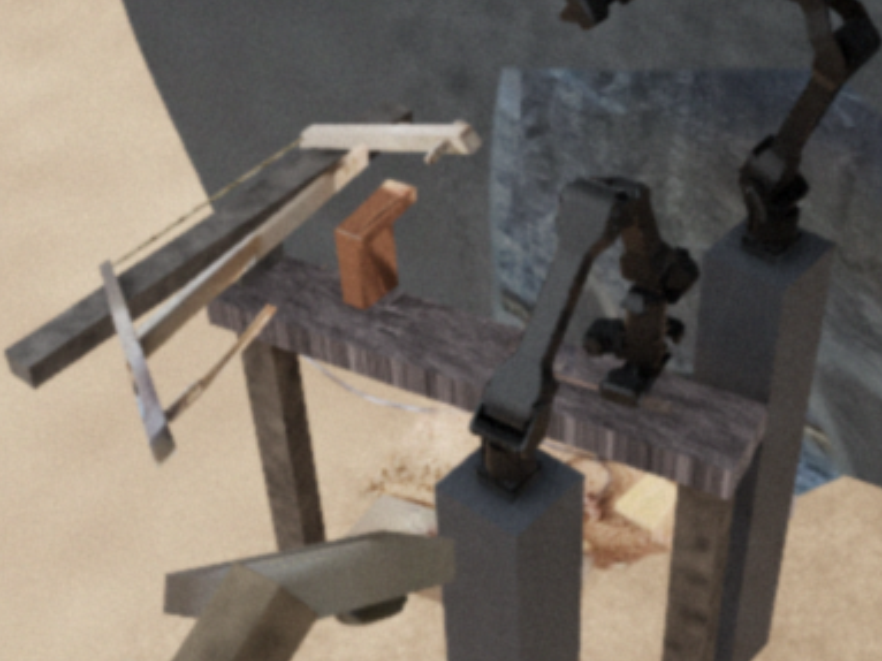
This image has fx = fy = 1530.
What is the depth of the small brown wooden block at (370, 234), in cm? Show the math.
Physical size ≈ 19.7 cm
Opposite edges: (355, 306), (381, 186)
Size in the image = √((381 − 355)² + (306 − 186)²) = 123 px
Distance from the camera = focal length × physical size ÷ size in the image = 1530 × 19.7 ÷ 123 = 245.0 cm
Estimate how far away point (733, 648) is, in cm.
283.5
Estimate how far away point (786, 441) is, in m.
2.531
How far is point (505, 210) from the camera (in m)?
3.076
